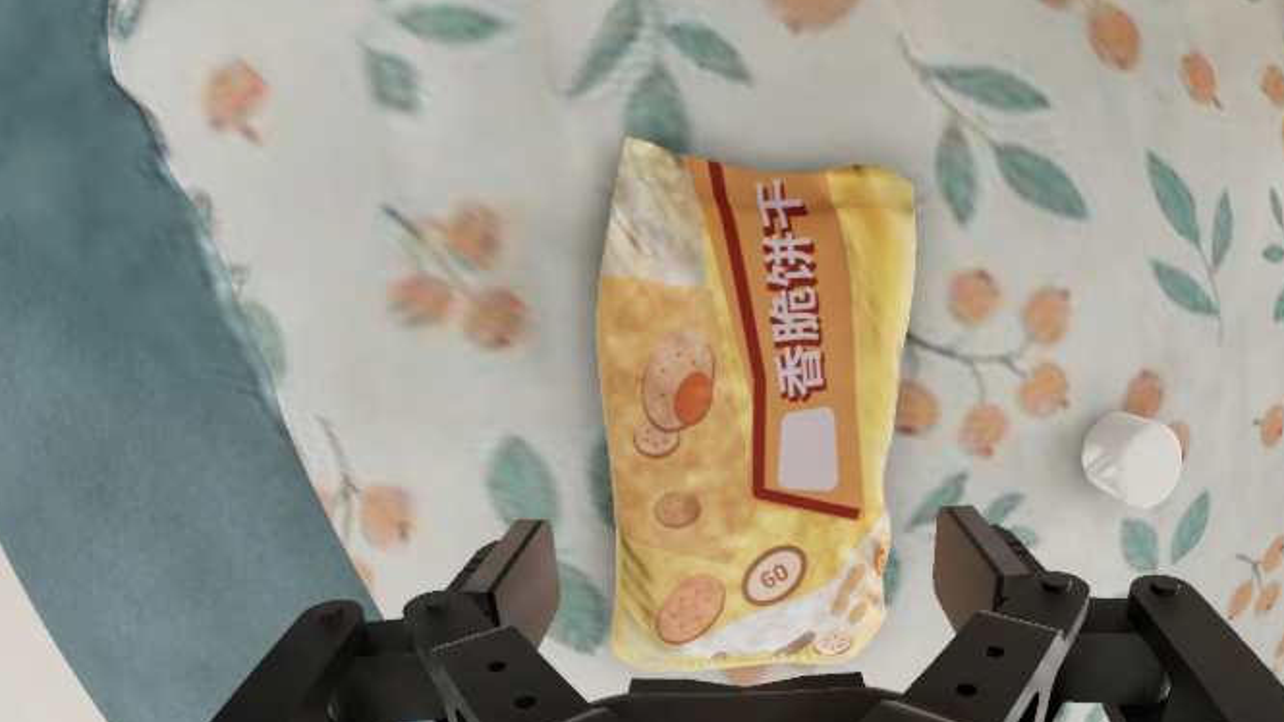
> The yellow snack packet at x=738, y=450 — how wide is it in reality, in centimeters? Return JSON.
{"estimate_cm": 8.4}
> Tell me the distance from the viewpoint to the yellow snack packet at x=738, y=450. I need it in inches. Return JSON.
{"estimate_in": 7.5}
